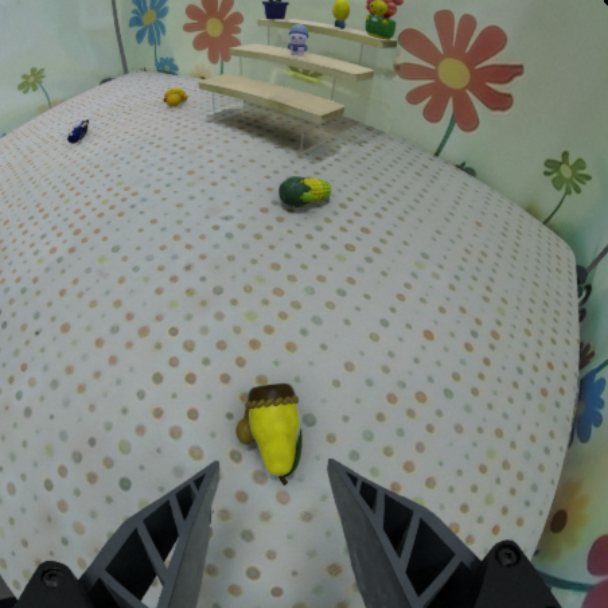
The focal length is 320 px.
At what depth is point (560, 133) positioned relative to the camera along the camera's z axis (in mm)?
273

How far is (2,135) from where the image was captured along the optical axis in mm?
406

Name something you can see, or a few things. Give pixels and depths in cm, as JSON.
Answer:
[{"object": "yellow brown figurine", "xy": [264, 420], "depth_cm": 15.4}, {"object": "corn cob figurine", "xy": [303, 194], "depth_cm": 27.2}, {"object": "colorful figurine", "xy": [384, 3], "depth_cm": 25.4}, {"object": "light wooden display shelf", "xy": [260, 90], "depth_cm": 33.0}]

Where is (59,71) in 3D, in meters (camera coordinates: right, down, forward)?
(-0.529, -0.548, 0.439)

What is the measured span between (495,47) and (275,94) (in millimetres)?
277

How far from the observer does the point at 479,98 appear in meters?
0.30

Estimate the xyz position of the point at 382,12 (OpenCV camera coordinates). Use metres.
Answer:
(0.109, -0.343, 0.264)

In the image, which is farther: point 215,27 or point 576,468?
point 215,27

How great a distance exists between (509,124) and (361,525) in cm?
45.6

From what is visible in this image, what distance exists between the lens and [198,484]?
79mm

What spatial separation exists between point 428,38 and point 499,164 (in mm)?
190

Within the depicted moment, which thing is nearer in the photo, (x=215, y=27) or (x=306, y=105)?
(x=306, y=105)

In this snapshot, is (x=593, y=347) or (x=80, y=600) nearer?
(x=80, y=600)

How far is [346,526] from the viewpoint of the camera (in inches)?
2.93

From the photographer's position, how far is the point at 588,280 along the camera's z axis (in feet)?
1.15

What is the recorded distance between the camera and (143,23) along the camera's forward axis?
457mm

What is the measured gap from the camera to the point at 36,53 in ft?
1.17

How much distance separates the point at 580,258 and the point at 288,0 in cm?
58.0
